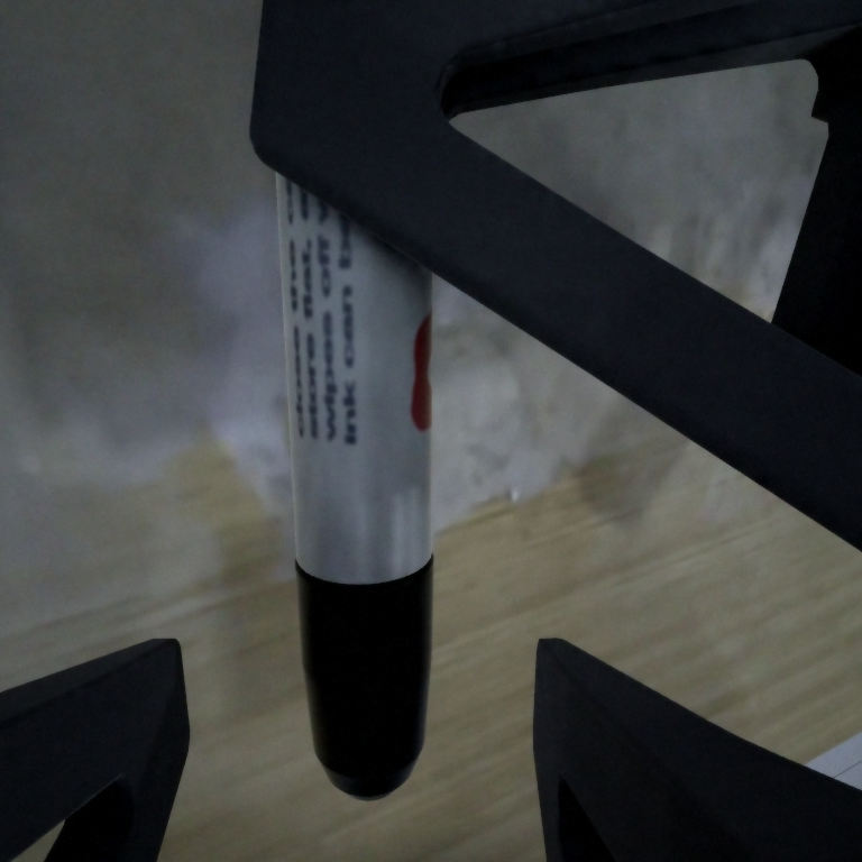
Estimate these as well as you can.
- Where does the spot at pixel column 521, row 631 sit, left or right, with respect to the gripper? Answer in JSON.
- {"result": "right"}
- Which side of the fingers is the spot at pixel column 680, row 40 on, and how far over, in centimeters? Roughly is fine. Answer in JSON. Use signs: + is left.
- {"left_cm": -3}
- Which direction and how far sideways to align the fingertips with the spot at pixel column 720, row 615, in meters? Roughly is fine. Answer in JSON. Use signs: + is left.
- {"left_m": -0.11}
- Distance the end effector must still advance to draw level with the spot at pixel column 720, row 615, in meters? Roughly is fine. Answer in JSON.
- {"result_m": 0.14}
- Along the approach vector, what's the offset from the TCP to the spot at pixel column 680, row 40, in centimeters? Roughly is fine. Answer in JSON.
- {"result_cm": 1}
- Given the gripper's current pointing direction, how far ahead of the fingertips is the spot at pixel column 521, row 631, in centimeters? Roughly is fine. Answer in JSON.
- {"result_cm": 11}
